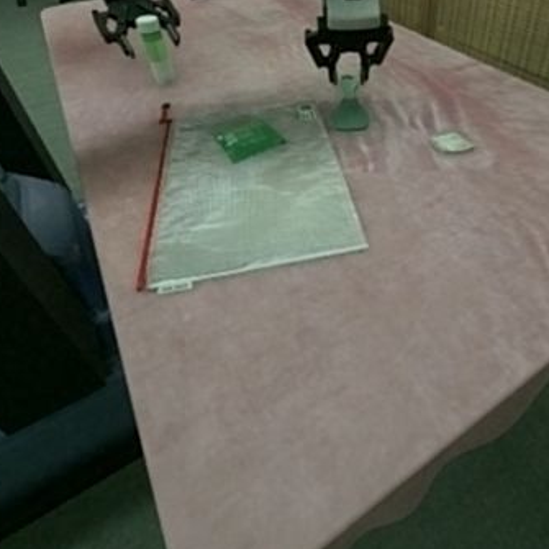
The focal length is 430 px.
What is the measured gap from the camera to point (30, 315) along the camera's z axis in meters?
0.65

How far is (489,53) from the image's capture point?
0.99 m

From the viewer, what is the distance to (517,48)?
90.4cm

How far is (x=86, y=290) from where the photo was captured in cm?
87.9

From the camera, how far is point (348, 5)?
43.9 cm

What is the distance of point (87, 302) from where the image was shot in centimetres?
89.9

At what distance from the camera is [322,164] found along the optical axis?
56.0 cm

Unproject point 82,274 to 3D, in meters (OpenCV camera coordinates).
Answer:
(-0.332, -0.020, 0.854)

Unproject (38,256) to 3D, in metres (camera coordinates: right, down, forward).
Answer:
(-0.338, -0.044, 0.706)

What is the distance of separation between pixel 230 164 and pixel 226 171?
15 millimetres

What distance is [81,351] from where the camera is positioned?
74.2 cm
